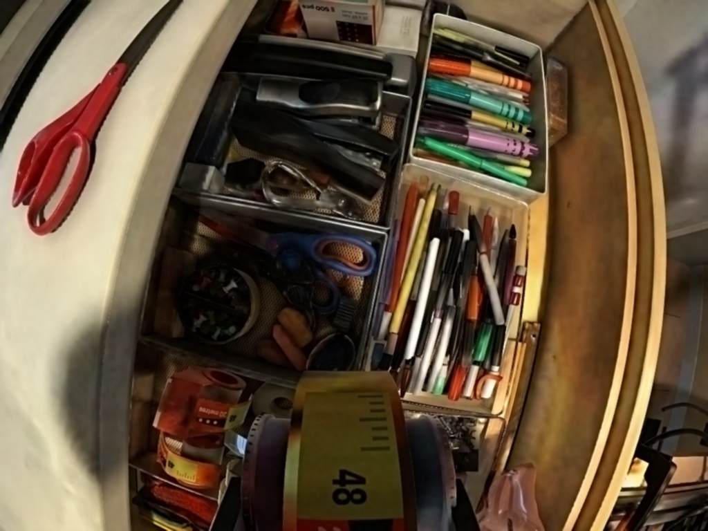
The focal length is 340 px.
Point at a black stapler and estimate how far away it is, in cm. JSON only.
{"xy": [361, 155], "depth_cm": 33.5}
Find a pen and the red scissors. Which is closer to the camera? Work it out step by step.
Pen: pixel (465, 350), depth ≈ 29.3 cm
Red scissors: pixel (49, 159), depth ≈ 13.6 cm
Compare the depths: 13.6 < 29.3
Answer: red scissors
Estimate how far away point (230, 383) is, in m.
0.317
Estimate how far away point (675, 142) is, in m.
0.500
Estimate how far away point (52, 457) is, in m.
0.128
